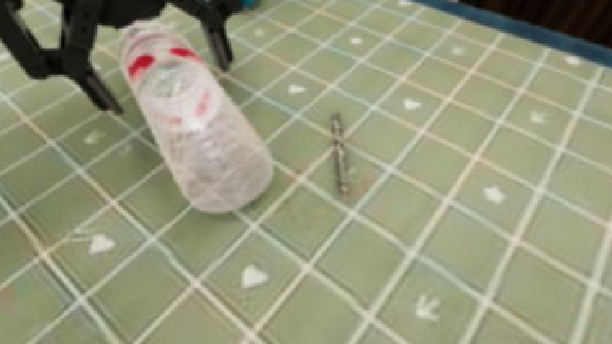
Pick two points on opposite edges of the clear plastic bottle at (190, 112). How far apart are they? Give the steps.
Actual span ~ 5.4 cm
Edge pixels: (154, 134), (225, 91)
Span in pixels = sqrt((225 - 154)**2 + (134 - 91)**2) = 83 px
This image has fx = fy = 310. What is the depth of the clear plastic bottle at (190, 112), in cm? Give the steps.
Distance from the camera = focal length * actual span / span in pixels = 310 * 5.4 / 83 = 20.2 cm
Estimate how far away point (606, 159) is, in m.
0.239
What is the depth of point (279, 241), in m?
0.206
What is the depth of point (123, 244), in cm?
20.6
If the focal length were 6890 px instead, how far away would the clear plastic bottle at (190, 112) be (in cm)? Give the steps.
Distance from the camera = focal length * actual span / span in pixels = 6890 * 5.4 / 83 = 448.3 cm
